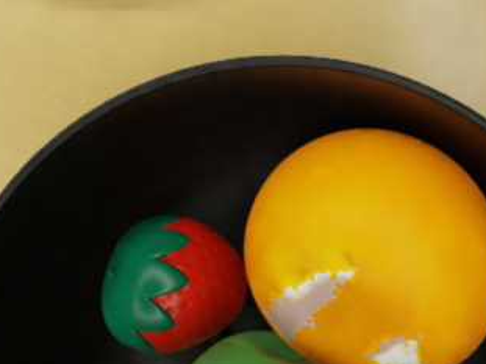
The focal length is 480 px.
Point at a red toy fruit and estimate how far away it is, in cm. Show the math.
Position in the image: (175, 275)
Edge pixels: (103, 284), (246, 284)
Apparent span = 246 - 103 = 143 px
Real span ≈ 4.3 cm
Distance = focal length * real span / apparent span = 480 * 4.3 / 143 = 14.4 cm
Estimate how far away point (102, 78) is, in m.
0.18
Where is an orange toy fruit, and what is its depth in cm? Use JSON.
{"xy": [335, 227], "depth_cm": 11.0}
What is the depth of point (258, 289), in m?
0.12
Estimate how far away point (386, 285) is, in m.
0.11
